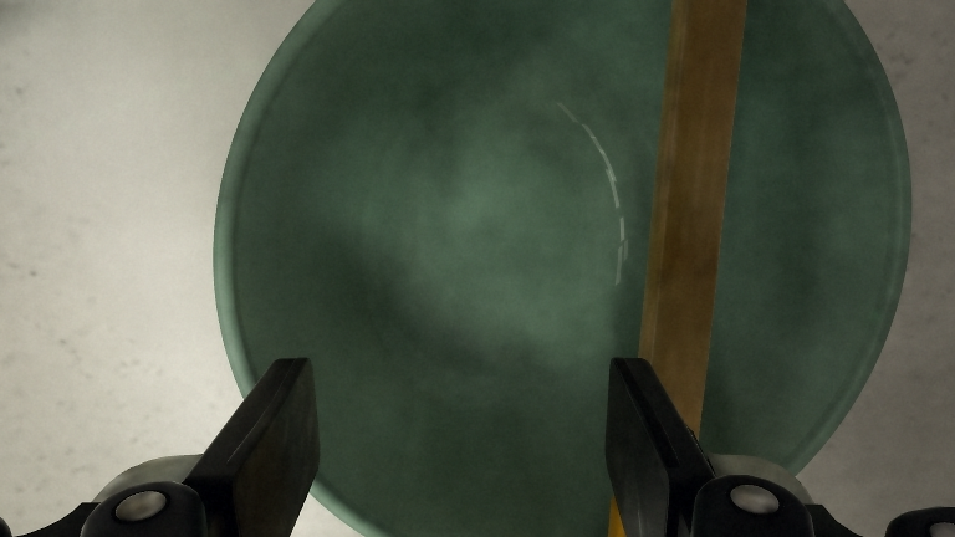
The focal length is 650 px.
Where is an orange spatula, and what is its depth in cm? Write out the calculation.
Location: (667, 298)
Edges: (651, 213), (722, 220)
Size in pixels = √((722 − 651)² + (220 − 213)²) = 71 px
True size ≈ 1.6 cm
Depth = focal length × true size ÷ size in pixels = 650 × 1.6 ÷ 71 = 14.6 cm
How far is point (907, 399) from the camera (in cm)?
28.4
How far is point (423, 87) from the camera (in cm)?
19.6
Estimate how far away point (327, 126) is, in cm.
17.1
